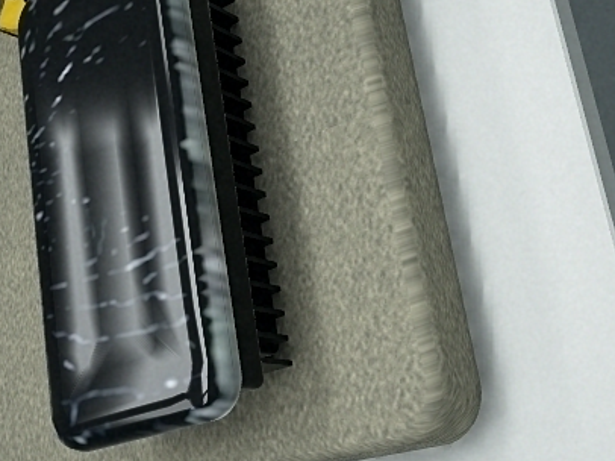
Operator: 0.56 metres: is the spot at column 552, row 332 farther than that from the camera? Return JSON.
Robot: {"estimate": false}
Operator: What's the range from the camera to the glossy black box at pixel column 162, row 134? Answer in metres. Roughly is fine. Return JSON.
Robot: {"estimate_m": 0.40}
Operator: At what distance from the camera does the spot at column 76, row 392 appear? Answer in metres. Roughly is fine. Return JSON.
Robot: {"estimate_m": 0.40}
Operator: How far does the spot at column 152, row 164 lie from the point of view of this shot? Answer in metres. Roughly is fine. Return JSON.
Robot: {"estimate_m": 0.40}
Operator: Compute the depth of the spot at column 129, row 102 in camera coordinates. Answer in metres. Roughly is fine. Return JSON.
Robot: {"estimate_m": 0.41}
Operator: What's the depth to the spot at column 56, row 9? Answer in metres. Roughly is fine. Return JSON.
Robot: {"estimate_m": 0.45}
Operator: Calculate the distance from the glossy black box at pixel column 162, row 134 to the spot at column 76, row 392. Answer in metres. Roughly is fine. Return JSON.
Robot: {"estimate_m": 0.11}
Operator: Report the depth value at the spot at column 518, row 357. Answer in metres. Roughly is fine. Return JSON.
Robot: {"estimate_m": 0.41}
